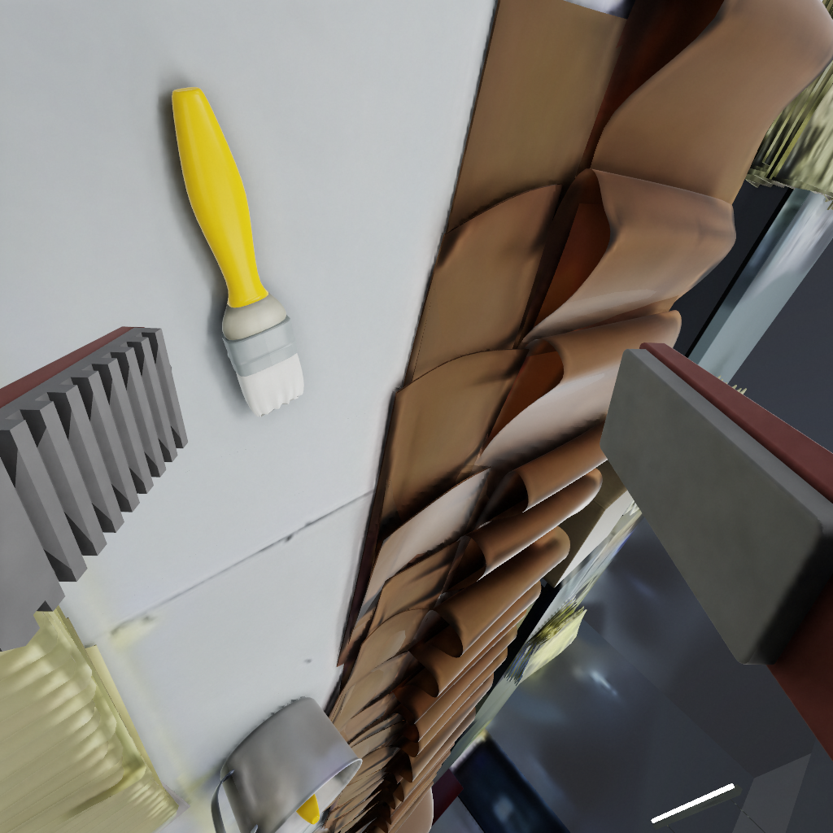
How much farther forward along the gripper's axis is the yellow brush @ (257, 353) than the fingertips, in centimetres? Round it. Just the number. 13
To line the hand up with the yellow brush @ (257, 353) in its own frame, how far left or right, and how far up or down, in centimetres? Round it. left by 7, then down by 5
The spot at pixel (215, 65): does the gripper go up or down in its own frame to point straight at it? up
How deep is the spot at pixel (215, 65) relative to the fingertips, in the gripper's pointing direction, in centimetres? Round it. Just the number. 12
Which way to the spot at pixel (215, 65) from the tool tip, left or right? left
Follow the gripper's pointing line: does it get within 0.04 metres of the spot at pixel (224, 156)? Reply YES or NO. NO
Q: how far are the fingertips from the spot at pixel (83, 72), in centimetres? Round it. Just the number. 15
